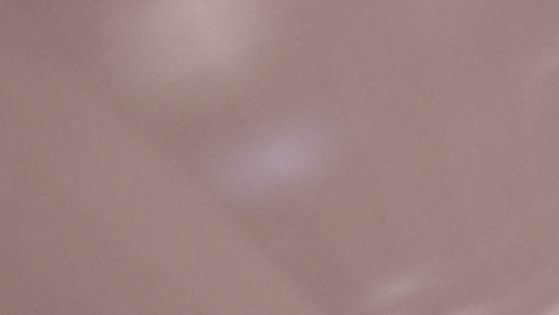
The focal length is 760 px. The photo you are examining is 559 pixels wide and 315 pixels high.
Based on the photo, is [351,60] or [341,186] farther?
[341,186]

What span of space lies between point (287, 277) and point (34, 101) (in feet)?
1.288

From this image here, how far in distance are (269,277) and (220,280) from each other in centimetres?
5.6

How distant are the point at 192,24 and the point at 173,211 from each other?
0.697ft

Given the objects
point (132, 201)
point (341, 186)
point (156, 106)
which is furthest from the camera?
point (341, 186)

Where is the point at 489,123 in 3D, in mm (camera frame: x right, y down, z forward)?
(186, -30, 667)

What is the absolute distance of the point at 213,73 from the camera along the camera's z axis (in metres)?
0.515

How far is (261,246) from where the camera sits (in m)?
0.735

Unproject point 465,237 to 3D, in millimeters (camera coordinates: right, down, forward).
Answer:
(211, 90, 855)

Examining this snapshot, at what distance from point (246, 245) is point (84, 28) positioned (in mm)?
325

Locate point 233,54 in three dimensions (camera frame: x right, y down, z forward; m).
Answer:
(-0.030, -0.068, 0.504)

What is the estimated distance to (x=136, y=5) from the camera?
44.8cm

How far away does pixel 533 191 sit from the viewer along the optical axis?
808 mm

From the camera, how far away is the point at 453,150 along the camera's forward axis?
2.262ft

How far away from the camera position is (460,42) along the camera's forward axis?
22.08 inches

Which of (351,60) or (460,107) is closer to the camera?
(351,60)

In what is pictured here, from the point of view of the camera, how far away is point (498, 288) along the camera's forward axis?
1.026m

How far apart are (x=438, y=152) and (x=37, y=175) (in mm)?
342

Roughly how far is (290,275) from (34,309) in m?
0.253

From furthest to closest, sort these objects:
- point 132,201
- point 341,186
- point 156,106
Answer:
point 341,186 > point 132,201 > point 156,106

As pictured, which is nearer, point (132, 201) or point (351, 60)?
point (351, 60)

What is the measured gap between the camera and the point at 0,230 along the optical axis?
59.4cm

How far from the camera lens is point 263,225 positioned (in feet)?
2.303
